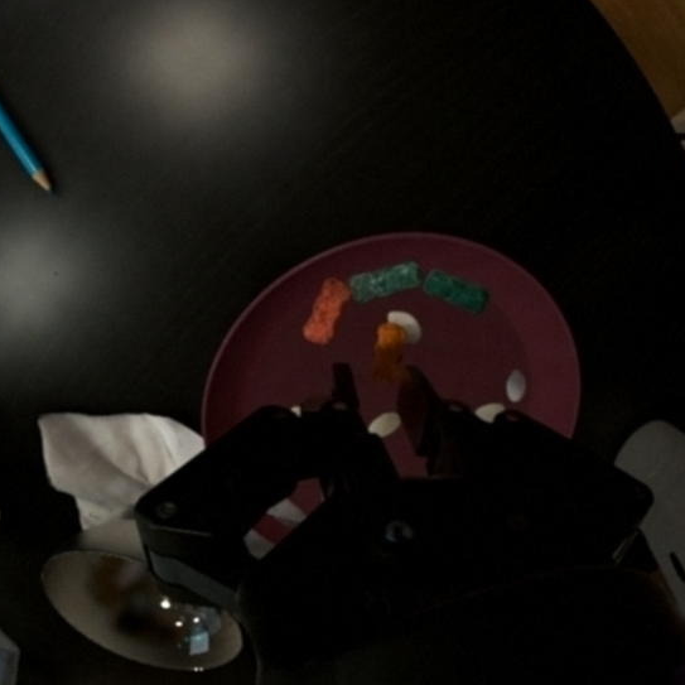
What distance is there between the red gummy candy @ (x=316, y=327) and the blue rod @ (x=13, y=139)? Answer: Roughly 17.5 cm.
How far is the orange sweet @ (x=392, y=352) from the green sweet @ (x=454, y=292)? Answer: 3.8 cm
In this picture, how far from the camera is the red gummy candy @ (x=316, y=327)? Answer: About 17.4 cm from the camera.
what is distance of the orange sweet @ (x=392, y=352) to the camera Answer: 17.8 cm, roughly.
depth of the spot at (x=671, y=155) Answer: That's 16.4 cm.
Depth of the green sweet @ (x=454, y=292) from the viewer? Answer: I'd estimate 17.2 cm.
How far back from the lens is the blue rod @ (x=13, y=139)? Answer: The blue rod @ (x=13, y=139) sits about 13.3 cm away.
